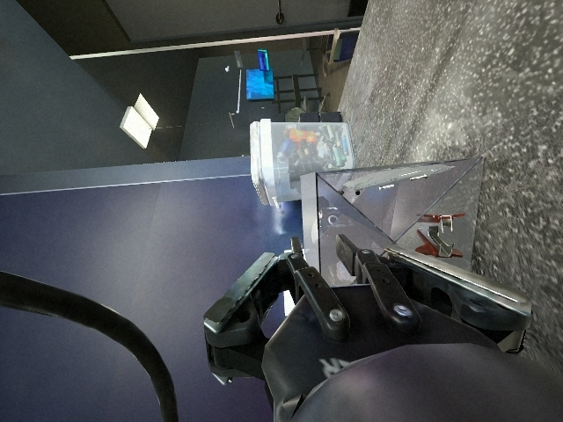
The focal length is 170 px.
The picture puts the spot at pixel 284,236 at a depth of 64.8 cm.
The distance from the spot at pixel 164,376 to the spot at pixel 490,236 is 25.0 cm.
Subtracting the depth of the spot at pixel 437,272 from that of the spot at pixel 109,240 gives 58.0 cm.
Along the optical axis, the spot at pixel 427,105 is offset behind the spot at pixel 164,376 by 14.8 cm.
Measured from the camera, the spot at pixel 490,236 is 15.4 cm away.
